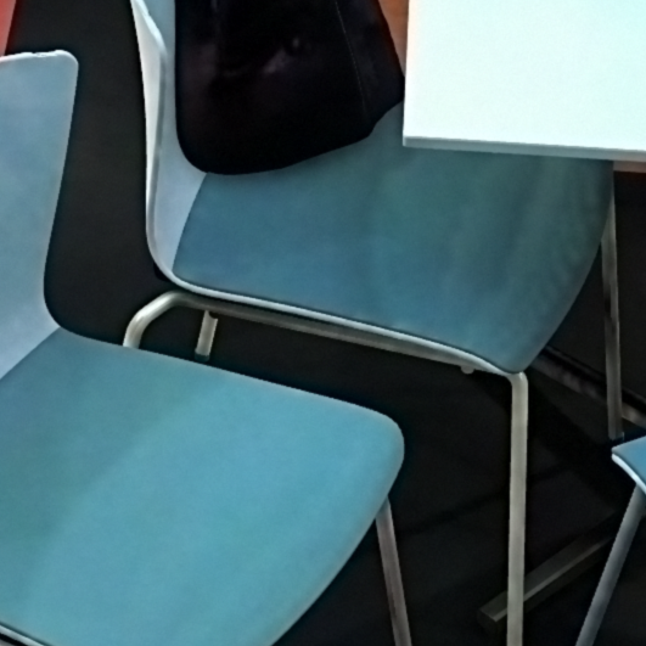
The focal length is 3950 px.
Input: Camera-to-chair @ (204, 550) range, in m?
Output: Seen from the camera, the chair @ (204, 550) lies at a depth of 3.65 meters.
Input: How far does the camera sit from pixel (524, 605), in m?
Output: Pixel (524, 605) appears at a camera distance of 4.26 meters.
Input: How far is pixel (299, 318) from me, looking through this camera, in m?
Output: Seen from the camera, pixel (299, 318) lies at a depth of 3.97 meters.
